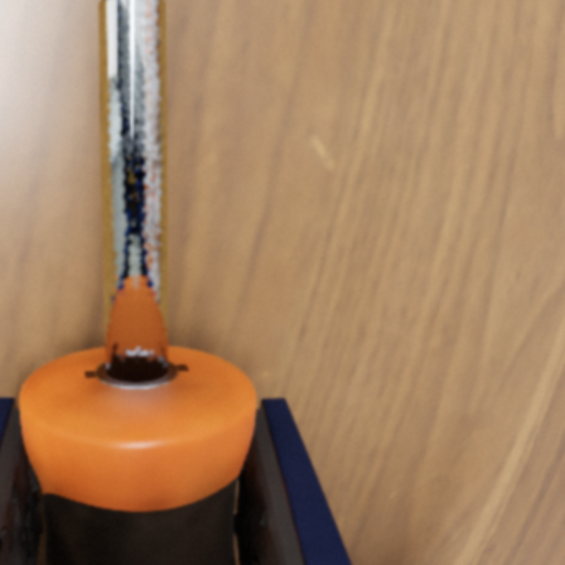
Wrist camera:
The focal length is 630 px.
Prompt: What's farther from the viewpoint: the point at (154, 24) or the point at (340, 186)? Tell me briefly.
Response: The point at (340, 186) is further.

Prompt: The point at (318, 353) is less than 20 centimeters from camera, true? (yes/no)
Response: Yes

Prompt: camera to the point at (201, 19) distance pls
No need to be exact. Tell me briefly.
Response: It's 11 centimeters away.

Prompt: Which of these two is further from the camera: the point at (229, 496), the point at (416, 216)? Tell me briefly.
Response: The point at (416, 216), by depth.

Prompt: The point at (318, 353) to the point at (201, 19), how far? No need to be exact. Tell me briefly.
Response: Straight line: 7 centimeters.

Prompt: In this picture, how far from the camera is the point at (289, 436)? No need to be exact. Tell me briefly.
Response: The camera is 9 centimeters from the point at (289, 436).

